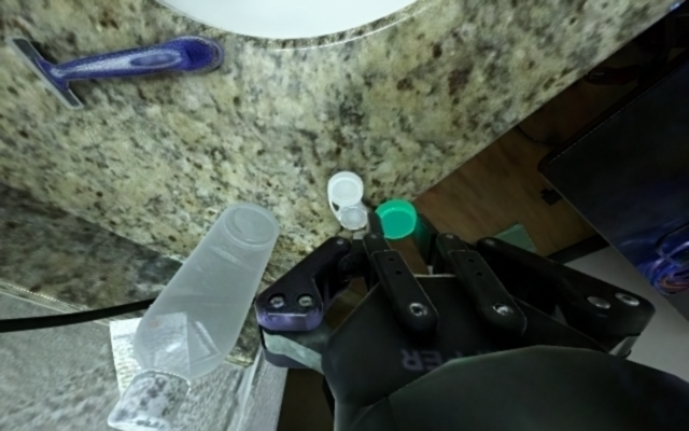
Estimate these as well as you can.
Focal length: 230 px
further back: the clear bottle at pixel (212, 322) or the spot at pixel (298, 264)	clear bottle at pixel (212, 322)
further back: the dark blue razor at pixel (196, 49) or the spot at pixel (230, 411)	spot at pixel (230, 411)
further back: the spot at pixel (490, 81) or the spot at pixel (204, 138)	spot at pixel (204, 138)
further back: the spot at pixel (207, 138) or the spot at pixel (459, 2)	spot at pixel (207, 138)
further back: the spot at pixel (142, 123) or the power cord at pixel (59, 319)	spot at pixel (142, 123)
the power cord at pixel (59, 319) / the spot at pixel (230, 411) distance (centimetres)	19
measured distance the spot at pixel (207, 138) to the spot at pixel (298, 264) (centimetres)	15
